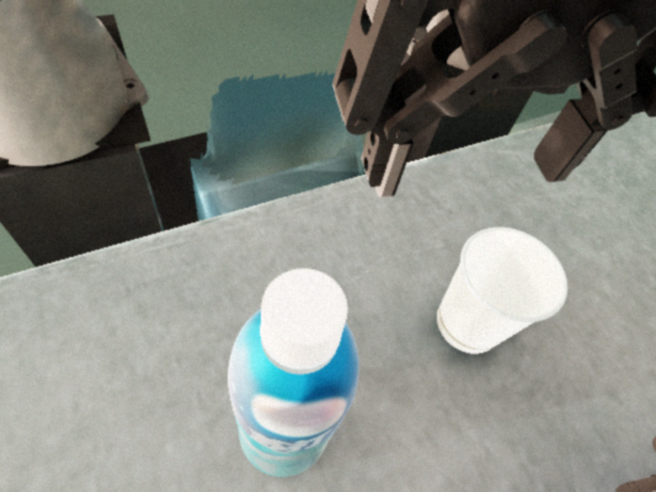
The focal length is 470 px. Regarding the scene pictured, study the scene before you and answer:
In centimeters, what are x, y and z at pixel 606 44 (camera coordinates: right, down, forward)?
(9.4, -6.8, 15.9)

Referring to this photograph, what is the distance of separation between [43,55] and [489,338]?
0.399 meters

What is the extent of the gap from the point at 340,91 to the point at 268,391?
4.67 inches

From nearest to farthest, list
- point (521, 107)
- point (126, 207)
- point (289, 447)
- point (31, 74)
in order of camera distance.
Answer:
1. point (289, 447)
2. point (31, 74)
3. point (126, 207)
4. point (521, 107)

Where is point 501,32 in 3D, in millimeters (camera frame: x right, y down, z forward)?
(58, -71, 157)

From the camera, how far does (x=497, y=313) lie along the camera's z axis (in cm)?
29.6

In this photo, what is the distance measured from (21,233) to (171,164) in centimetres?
71.4

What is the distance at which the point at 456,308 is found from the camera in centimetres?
33.8

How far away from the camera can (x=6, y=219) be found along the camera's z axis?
1.490 ft

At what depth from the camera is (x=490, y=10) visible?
0.488 ft

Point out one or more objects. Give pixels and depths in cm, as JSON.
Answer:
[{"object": "bottle", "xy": [297, 421], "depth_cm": 18.7}]

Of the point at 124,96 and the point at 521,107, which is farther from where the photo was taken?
the point at 521,107

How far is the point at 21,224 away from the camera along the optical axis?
0.466 m

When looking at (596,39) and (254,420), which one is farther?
(254,420)

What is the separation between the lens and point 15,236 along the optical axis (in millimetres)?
476

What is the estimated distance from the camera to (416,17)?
5.69 inches

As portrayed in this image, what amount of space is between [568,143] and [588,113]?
17 mm

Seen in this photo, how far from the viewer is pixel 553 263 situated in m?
0.325
